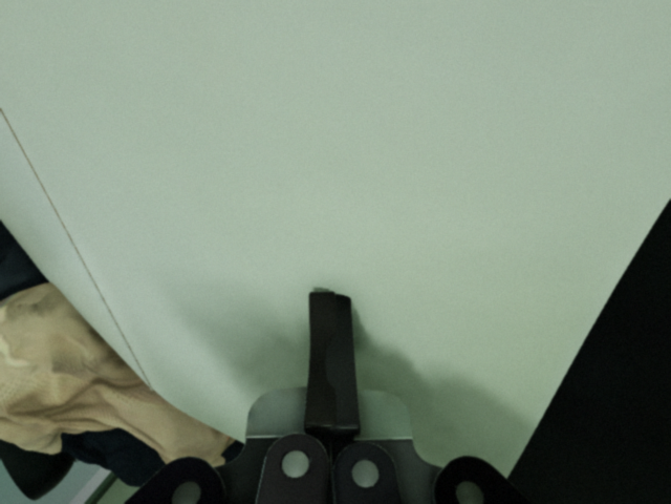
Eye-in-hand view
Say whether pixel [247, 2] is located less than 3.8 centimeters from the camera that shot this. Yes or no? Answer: no
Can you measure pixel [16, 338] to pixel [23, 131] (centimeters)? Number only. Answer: 21.0
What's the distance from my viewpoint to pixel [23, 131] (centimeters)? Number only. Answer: 14.8
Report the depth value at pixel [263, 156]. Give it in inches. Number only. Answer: 4.0
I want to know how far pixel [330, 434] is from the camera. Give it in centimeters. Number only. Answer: 9.5
